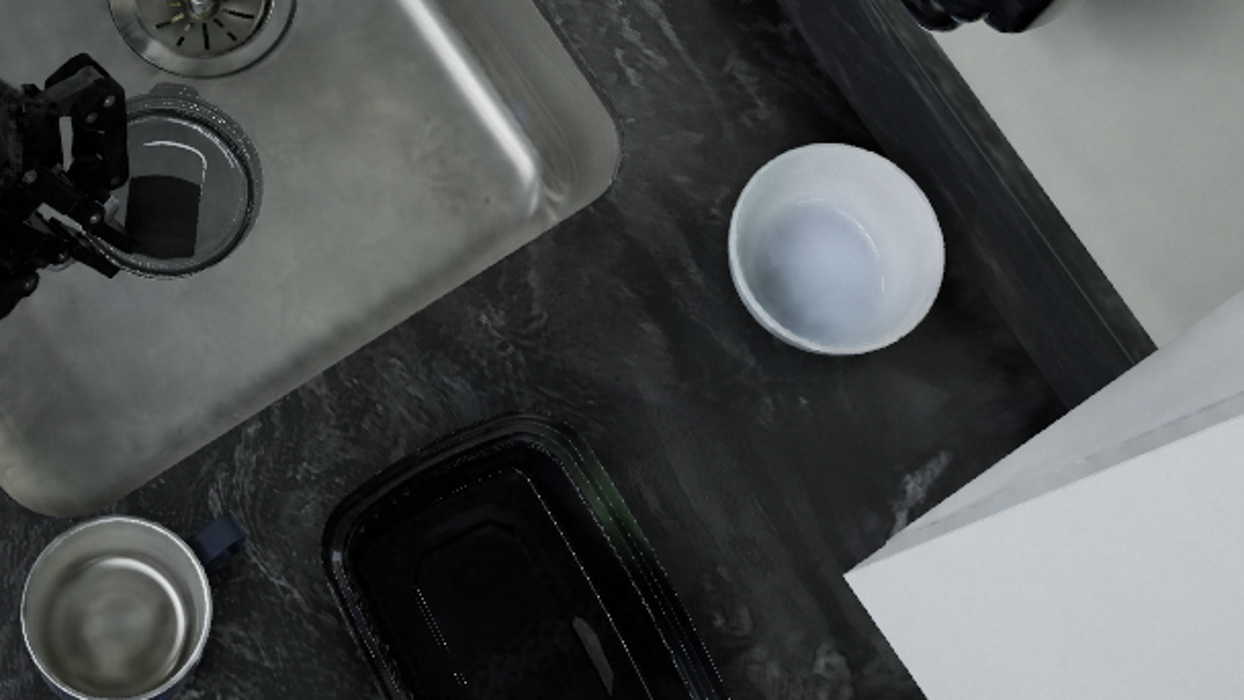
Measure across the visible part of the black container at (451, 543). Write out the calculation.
Physical size ≈ 15.8 cm
Edge pixels: (376, 688), (652, 550)
Apparent size = √((652 − 376)² + (688 − 550)²) = 309 px
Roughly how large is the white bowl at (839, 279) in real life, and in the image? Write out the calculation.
Physical size ≈ 12.0 cm
Edge pixels: (728, 249), (945, 249)
Apparent size = 945 − 728 = 217 px
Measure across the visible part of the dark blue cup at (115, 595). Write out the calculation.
Physical size ≈ 8.9 cm
Edge pixels: (32, 564), (208, 630)
Apparent size = √((208 − 32)² + (630 − 564)²) = 188 px
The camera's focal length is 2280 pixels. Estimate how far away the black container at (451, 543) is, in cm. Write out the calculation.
Distance = focal length × physical size / apparent size = 2280 × 15.8 / 309 = 116.6 cm
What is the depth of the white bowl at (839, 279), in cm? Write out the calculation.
Distance = focal length × physical size / apparent size = 2280 × 12.0 / 217 = 126.1 cm
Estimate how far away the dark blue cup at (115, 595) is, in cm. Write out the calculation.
Distance = focal length × physical size / apparent size = 2280 × 8.9 / 188 = 107.9 cm
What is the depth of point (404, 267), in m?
1.39
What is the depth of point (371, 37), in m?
1.43
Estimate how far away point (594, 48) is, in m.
1.29
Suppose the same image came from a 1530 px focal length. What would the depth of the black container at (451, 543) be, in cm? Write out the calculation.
Distance = focal length × physical size / apparent size = 1530 × 15.8 / 309 = 78.2 cm
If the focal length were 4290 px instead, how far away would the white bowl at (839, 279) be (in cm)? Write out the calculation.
Distance = focal length × physical size / apparent size = 4290 × 12.0 / 217 = 237.2 cm
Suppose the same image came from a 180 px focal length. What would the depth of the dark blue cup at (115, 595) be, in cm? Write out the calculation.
Distance = focal length × physical size / apparent size = 180 × 8.9 / 188 = 8.5 cm
